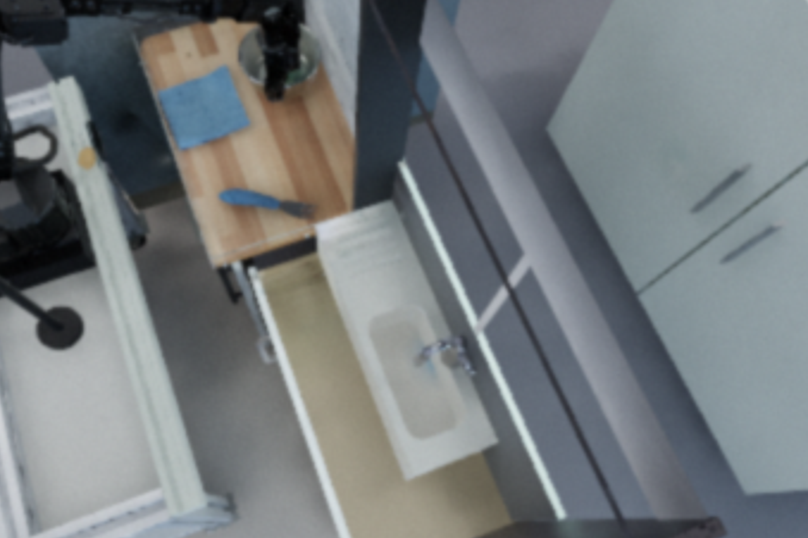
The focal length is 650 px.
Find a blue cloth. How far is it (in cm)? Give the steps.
Location: (203, 113)
Endpoints: (169, 122), (238, 95)
Span in pixels = √((238 − 169)² + (122 − 95)²) = 74 px
Real span ≈ 10.8 cm
Depth = focal length × real span ÷ span in pixels = 650 × 10.8 ÷ 74 = 94.9 cm
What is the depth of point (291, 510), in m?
1.274
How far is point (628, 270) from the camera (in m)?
1.392
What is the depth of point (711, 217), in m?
1.099
